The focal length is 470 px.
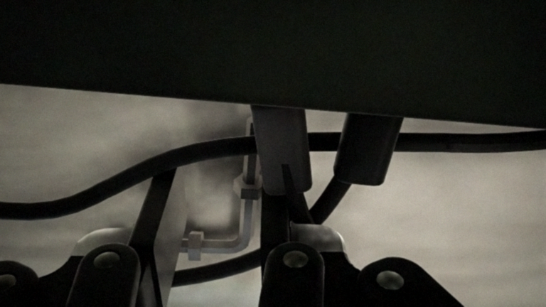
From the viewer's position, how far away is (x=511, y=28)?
81 millimetres

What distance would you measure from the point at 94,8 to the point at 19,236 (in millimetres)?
110

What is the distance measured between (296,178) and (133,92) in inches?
1.65

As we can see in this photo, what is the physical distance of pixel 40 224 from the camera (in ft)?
0.522

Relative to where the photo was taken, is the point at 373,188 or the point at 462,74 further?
the point at 373,188

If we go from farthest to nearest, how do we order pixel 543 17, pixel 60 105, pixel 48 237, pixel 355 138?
pixel 48 237 → pixel 60 105 → pixel 355 138 → pixel 543 17

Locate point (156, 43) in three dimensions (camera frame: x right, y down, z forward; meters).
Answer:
(-0.021, -0.020, 0.086)

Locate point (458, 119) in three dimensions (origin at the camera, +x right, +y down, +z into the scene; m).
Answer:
(0.035, -0.007, 0.091)

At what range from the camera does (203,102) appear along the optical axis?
0.444ft

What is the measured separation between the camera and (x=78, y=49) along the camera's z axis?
0.286 feet

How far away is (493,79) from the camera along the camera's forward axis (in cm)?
8.6

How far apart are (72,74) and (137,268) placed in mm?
40

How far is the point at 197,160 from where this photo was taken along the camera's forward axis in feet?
0.408

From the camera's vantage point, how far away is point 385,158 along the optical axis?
108 millimetres

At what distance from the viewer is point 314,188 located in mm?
151

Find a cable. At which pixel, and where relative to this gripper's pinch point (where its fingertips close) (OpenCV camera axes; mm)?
(23, 213), offset (-55, 7, -9)

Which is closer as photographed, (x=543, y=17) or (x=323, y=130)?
(x=543, y=17)
